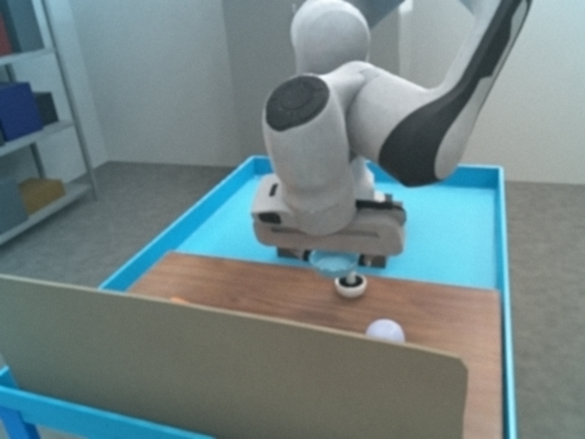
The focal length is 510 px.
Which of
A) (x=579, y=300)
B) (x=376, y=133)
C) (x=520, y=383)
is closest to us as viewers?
(x=376, y=133)

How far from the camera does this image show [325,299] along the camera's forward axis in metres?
0.765

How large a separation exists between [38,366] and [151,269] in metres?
0.281

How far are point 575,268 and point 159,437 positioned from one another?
213.5cm

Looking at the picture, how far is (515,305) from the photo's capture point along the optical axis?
6.569ft

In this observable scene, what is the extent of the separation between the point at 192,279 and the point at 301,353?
0.416m

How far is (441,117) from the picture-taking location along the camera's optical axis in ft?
1.641

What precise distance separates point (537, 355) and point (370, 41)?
1.561 metres

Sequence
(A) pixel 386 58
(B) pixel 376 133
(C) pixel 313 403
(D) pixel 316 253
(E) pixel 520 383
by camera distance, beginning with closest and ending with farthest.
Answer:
(C) pixel 313 403, (B) pixel 376 133, (D) pixel 316 253, (E) pixel 520 383, (A) pixel 386 58

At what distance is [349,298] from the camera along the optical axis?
76.2 centimetres

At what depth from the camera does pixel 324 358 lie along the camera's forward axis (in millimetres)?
461

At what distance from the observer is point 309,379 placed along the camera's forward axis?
481 millimetres

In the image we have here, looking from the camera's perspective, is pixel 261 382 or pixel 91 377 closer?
pixel 261 382

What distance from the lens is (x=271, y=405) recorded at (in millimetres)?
519

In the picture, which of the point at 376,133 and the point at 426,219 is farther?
the point at 426,219

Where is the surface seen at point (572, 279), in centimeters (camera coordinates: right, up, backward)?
(116.5, -24.9, -213.1)

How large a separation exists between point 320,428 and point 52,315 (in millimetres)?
315

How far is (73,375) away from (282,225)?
30.8 centimetres

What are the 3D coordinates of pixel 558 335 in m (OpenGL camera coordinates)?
(0.950, -0.414, -1.833)

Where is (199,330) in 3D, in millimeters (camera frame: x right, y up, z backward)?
(-90, -108, -497)

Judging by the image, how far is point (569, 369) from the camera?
1.678m

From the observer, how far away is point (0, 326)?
0.612m
